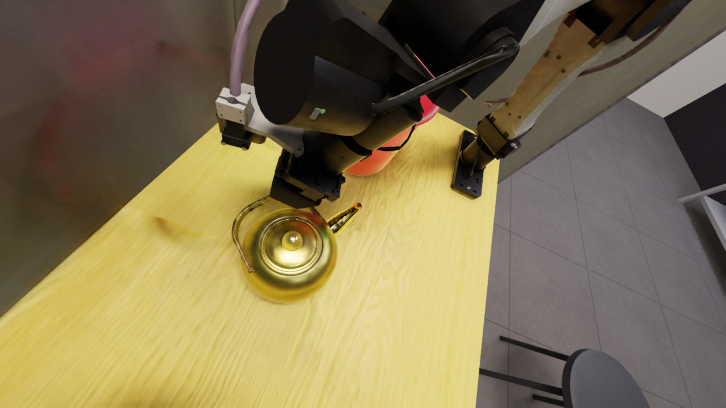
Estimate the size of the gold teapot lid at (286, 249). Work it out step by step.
True span ~ 7.6 cm
Endpoints: (269, 267), (312, 224)
Span in pixels = sqrt((312 - 269)**2 + (267 - 224)**2) = 61 px
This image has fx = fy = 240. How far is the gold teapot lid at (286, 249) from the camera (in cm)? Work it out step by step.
Distance = focal length * true span / span in pixels = 240 * 7.6 / 61 = 29.9 cm
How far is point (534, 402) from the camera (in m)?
1.122
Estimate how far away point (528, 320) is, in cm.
130.6
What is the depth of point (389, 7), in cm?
17.3
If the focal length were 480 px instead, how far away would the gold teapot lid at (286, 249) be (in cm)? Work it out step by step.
Distance = focal length * true span / span in pixels = 480 * 7.6 / 61 = 59.8 cm
